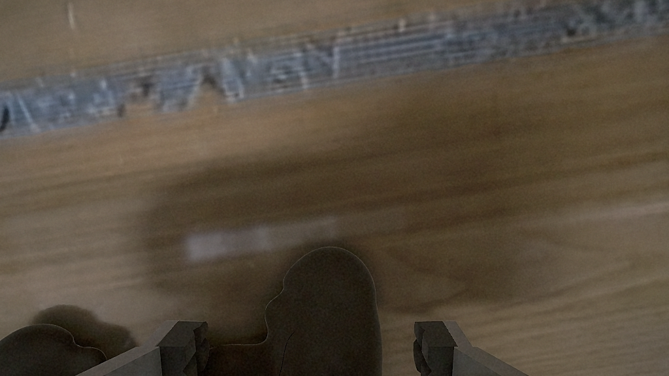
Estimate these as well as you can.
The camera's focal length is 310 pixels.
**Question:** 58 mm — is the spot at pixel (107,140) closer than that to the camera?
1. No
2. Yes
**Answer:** 1

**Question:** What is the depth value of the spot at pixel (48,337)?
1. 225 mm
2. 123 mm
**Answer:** 2

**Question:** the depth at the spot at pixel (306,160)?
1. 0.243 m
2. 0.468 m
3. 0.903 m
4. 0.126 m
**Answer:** 4

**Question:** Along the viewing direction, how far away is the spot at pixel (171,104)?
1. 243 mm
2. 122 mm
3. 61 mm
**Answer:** 2

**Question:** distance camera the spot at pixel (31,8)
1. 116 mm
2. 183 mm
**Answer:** 1

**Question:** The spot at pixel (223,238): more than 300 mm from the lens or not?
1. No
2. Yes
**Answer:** 1

